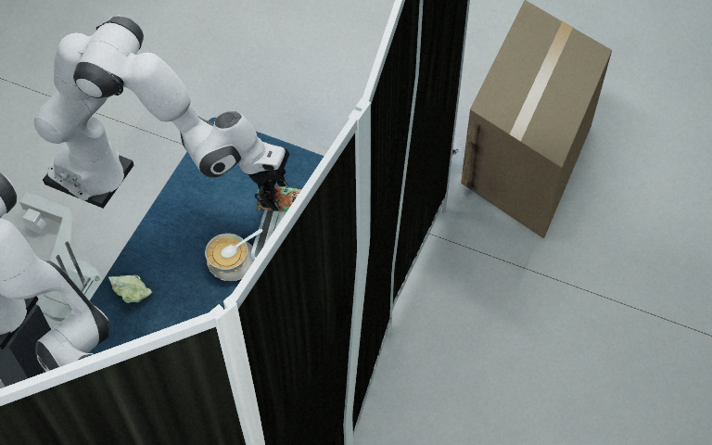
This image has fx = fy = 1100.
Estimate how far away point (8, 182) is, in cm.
241.1
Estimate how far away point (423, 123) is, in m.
3.089
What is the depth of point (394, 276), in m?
3.550
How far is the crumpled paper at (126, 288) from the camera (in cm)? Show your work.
Real size ≈ 7.3 cm
Endpoints: (118, 295), (139, 277)
Apparent size = √((139 - 118)² + (295 - 277)²) = 28 px
Distance from the camera = focal length · real size / apparent size = 1100 · 7.3 / 28 = 286.8 cm
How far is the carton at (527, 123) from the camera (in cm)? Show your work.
Real size ≈ 69.7 cm
Endpoints: (494, 204), (569, 25)
Apparent size = √((569 - 494)² + (204 - 25)²) = 194 px
Distance from the camera = focal length · real size / apparent size = 1100 · 69.7 / 194 = 395.2 cm
